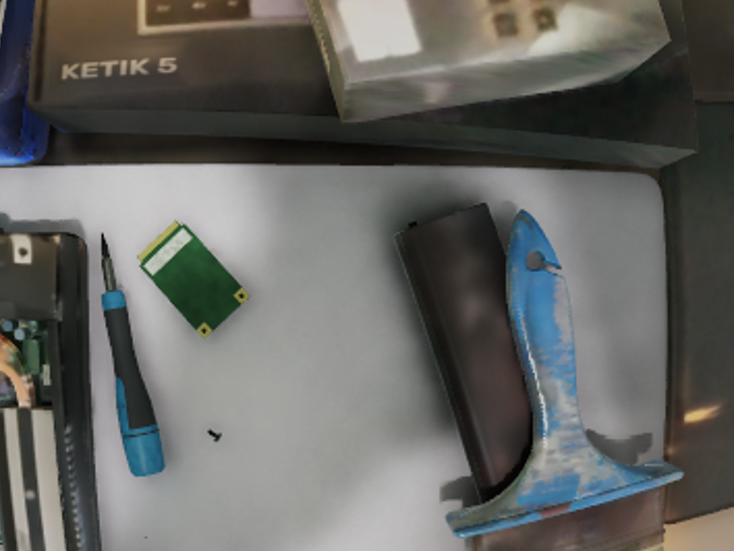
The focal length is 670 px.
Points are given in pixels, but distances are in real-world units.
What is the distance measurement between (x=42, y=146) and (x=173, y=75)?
3.27 inches

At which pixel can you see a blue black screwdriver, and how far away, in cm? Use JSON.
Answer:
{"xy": [135, 436], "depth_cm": 28.9}

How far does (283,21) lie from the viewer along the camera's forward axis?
278mm

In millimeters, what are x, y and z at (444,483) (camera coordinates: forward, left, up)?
(315, -38, -101)

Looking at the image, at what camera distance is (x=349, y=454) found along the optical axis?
0.31 m

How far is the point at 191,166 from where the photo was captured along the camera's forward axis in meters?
0.31

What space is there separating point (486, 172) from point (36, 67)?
21.9 centimetres

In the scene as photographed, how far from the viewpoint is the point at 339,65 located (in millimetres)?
226

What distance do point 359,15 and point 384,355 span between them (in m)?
0.16

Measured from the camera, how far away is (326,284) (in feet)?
1.04

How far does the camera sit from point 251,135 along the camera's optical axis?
316mm

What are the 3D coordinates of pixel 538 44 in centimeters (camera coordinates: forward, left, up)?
(22.7, -6.2, 8.2)

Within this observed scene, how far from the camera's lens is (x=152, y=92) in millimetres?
273

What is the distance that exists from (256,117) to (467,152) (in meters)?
0.11

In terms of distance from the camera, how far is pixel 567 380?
285mm
